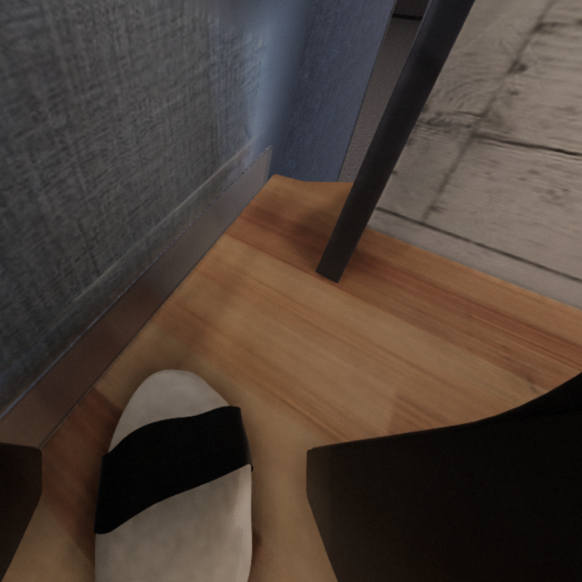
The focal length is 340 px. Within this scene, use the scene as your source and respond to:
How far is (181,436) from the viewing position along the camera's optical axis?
0.307ft

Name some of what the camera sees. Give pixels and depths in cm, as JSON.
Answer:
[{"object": "white oval toy", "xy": [158, 532], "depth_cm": 8.6}]

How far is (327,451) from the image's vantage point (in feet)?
0.295

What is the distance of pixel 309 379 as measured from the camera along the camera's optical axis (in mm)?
148

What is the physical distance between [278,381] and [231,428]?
4.2 centimetres

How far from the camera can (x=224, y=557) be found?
9.4cm

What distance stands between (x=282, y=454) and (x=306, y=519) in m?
0.015

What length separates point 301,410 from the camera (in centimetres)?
14.1

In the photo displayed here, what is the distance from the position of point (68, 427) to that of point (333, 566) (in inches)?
3.23

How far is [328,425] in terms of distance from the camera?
141 millimetres

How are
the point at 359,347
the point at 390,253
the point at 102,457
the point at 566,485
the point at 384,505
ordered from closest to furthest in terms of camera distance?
the point at 566,485, the point at 384,505, the point at 102,457, the point at 359,347, the point at 390,253

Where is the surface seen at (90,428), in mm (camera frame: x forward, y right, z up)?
(118, -69, -43)

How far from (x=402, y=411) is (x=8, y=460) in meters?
0.120

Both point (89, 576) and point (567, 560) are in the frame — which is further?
point (89, 576)

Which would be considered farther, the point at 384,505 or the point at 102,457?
the point at 102,457

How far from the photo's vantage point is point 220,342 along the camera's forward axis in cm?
14.6

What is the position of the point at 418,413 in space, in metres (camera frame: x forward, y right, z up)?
(0.152, 0.035, -0.034)

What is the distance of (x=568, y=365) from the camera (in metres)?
0.180
